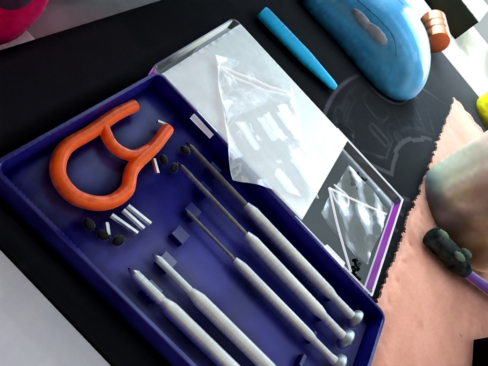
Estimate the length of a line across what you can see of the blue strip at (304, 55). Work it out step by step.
Real size ≈ 6.0 cm
Opposite edges: (261, 10), (335, 88)
Apparent size = √((335 − 261)² + (88 − 10)²) = 108 px
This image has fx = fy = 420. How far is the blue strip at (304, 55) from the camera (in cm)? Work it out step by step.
Distance from the camera = focal length × real size / apparent size = 420 × 6.0 / 108 = 23.3 cm
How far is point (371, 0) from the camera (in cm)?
25.7
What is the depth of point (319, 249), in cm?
16.7
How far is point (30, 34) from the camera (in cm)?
14.7
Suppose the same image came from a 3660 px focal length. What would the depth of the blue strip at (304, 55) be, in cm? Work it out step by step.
Distance from the camera = focal length × real size / apparent size = 3660 × 6.0 / 108 = 203.3 cm
